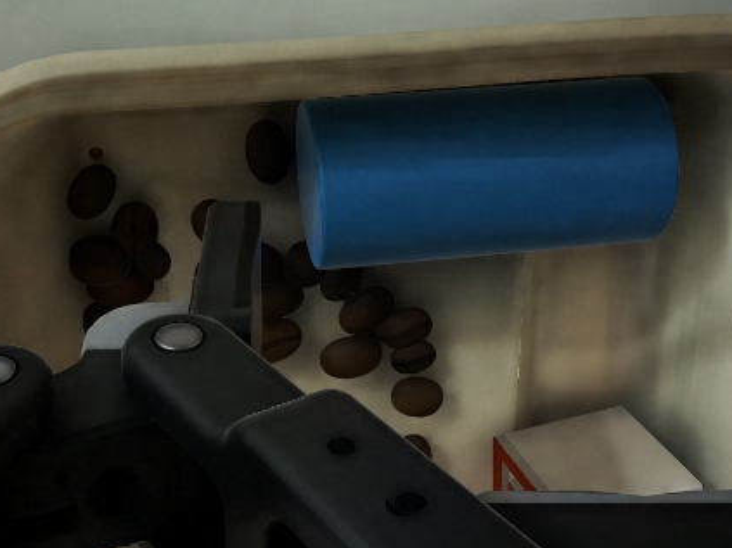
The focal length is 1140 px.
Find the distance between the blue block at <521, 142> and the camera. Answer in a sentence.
I'd say 183 millimetres.
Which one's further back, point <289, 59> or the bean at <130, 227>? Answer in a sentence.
That would be the bean at <130, 227>.
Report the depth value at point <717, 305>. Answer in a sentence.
I'd estimate 216 millimetres.
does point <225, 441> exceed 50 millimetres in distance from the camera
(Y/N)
Y
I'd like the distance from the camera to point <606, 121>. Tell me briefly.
186 millimetres, roughly.
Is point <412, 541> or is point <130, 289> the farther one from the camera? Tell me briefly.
Farther: point <130, 289>
